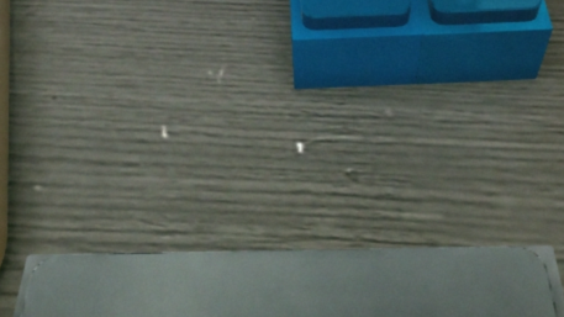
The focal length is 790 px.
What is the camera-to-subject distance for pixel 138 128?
0.201 m

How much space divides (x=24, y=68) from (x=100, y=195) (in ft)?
0.160

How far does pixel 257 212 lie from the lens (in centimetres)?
18.6

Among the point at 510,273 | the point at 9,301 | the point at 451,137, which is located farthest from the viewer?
the point at 451,137

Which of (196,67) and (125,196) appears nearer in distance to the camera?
(125,196)

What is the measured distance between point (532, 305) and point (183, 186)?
0.117 meters

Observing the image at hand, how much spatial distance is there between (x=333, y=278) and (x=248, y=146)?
0.362ft

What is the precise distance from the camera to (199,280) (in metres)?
0.089

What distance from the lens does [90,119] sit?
20.4 cm

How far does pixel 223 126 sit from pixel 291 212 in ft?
0.102

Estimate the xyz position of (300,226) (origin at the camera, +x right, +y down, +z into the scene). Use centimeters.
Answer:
(0.4, 1.6, 18.3)

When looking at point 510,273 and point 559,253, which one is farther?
point 559,253

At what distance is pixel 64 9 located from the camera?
227mm

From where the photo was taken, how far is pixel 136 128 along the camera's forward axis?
20.1cm

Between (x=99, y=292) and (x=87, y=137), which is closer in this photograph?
(x=99, y=292)

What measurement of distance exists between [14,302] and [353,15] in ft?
0.332

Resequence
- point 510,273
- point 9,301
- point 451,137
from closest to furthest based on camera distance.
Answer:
point 510,273 → point 9,301 → point 451,137

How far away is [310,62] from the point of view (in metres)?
0.198

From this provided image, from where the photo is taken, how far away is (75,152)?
7.80 inches

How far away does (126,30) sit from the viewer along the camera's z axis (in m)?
0.222

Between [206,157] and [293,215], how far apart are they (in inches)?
1.07

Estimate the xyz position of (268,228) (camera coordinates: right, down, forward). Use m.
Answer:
(-0.003, 0.016, 0.183)

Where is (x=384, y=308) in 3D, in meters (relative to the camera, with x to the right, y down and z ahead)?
(0.011, 0.016, 0.086)
